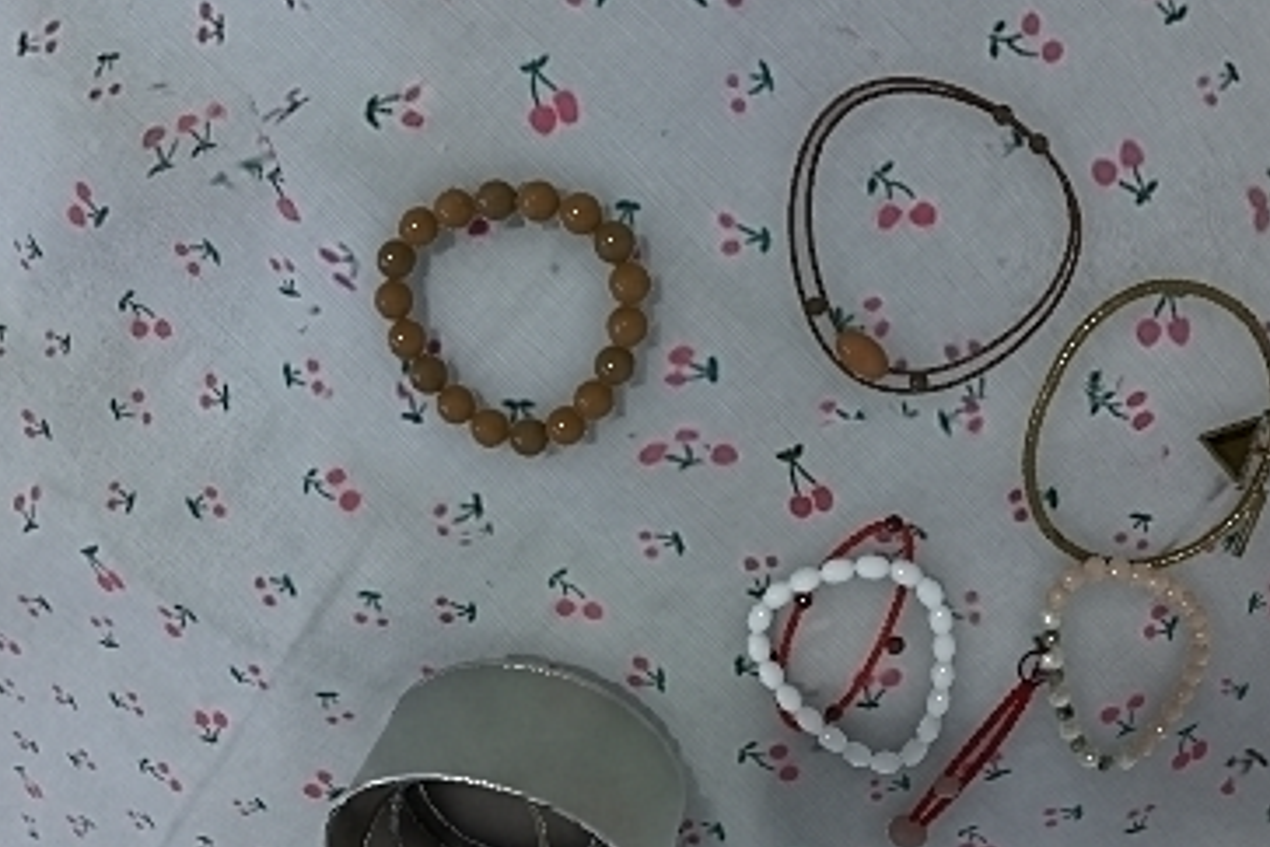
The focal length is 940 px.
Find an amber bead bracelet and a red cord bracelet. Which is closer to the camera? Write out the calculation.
Amber bead bracelet: at (621, 320), depth ≈ 22.6 cm
Red cord bracelet: at (907, 831), depth ≈ 25.5 cm
Comparison: 22.6 < 25.5
Closer: amber bead bracelet
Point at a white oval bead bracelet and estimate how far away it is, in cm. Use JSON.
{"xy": [771, 670], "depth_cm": 25.3}
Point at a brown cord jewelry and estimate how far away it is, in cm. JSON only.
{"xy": [851, 355], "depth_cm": 22.1}
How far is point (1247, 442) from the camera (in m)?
0.20
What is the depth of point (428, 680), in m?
0.27
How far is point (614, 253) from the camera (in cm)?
22.1
